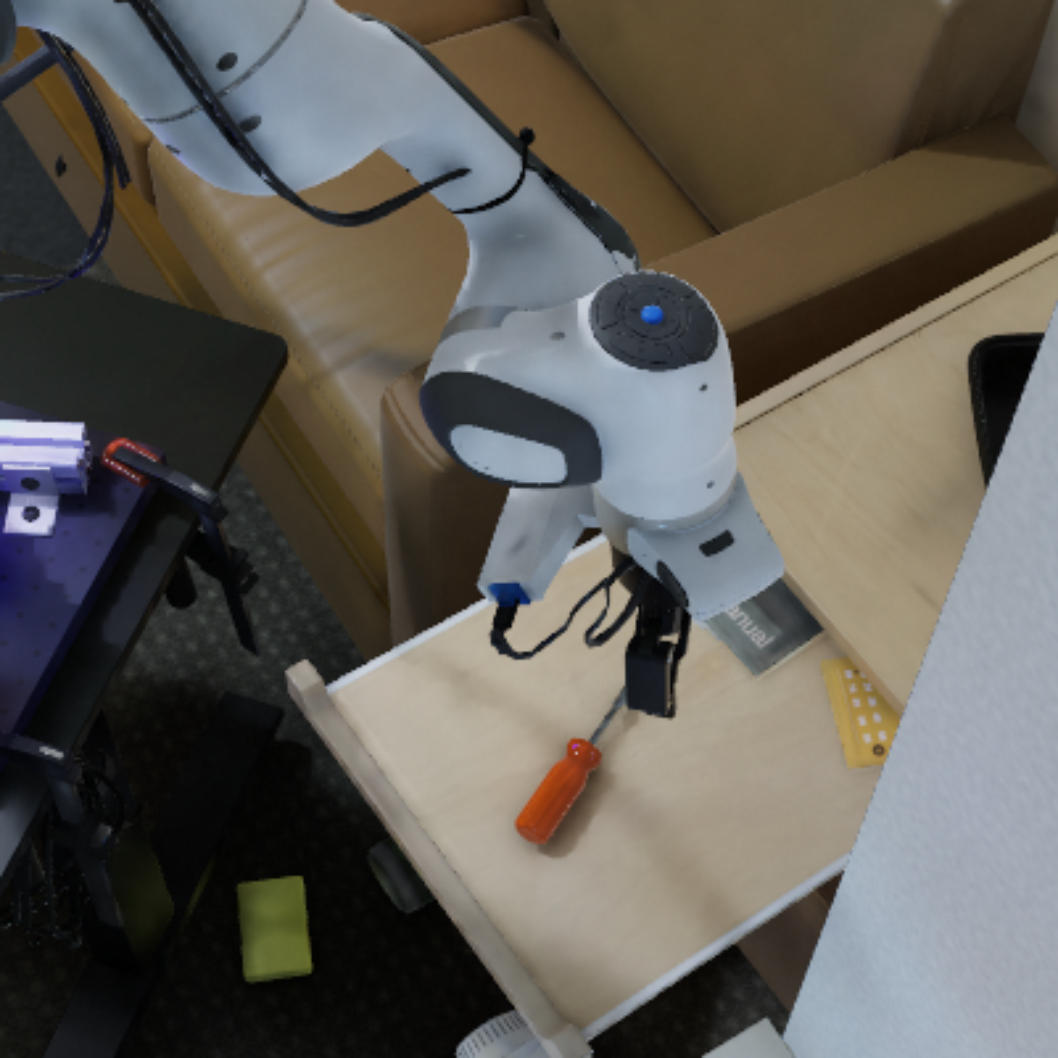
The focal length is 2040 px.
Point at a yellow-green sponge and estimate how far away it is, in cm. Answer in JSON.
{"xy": [265, 906], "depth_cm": 219.2}
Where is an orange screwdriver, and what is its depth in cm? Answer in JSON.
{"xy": [547, 798], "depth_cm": 152.1}
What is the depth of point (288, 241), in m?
2.104
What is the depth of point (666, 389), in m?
1.107
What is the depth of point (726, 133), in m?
2.124
